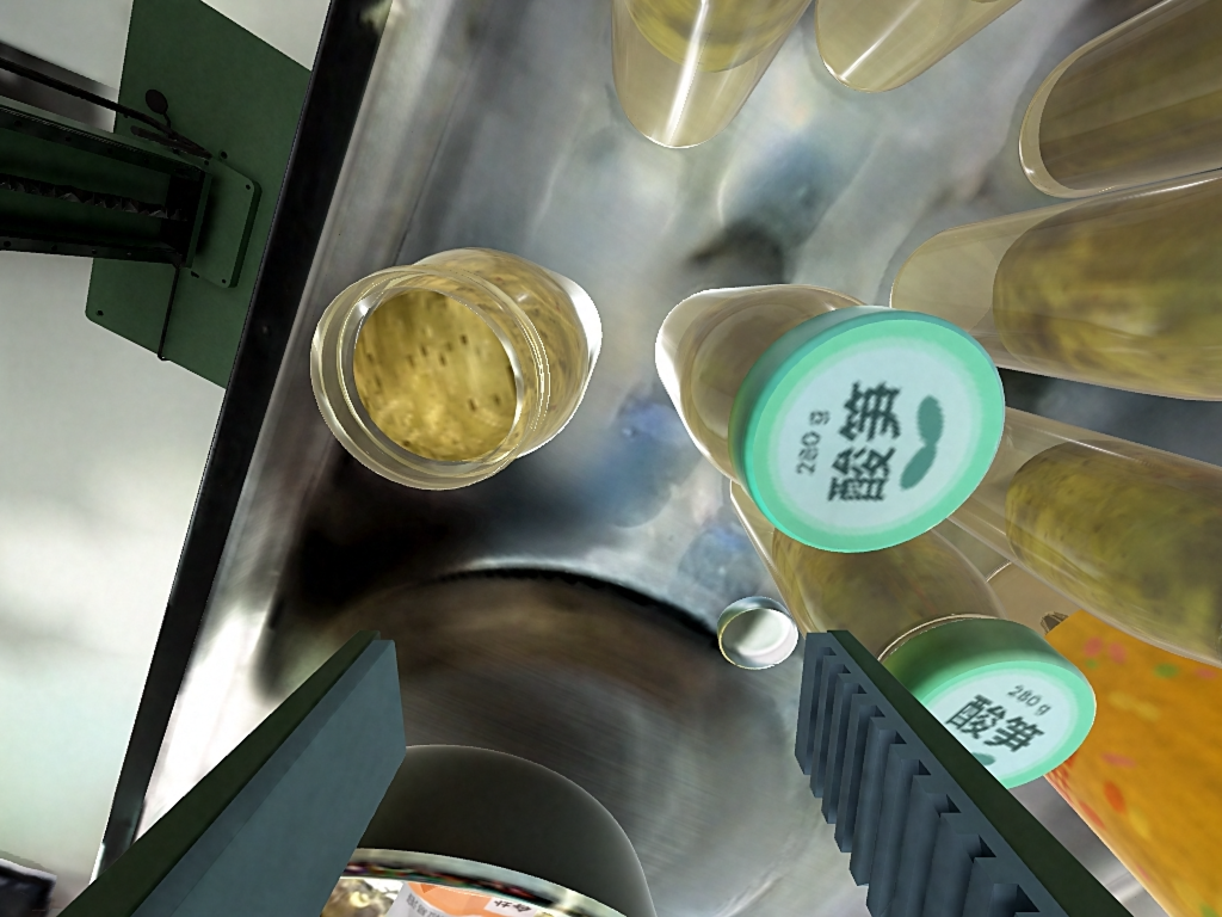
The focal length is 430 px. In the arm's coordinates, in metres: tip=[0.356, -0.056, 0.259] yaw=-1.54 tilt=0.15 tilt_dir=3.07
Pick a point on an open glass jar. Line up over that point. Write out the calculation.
Open glass jar: pixel (408, 376)
Spot straight below the gripper: (614, 416)
Offset right in the picture ≈ -0.043 m
Offset up in the picture ≈ 0.047 m
Picture right, in the arm's axes = (cos(yaw), sin(yaw)) = (cos(-1.54), sin(-1.54)) = (0.031, -1.000)
Picture up, in the arm's axes = (-sin(yaw), cos(yaw)) = (1.000, 0.031)
Move = offset right × picture right + offset up × picture up = -0.043 × (0.031, -1.000) + 0.047 × (1.000, 0.031) = (0.046, 0.044) m
New position = tip + move = (0.356, -0.056) + (0.046, 0.044) = (0.402, -0.012) m
Length of the move = √(0.046² + 0.044²) = 0.064 m
Lined up to begin with (within 0.02 m)? 0.064 ≥ 0.02, so no
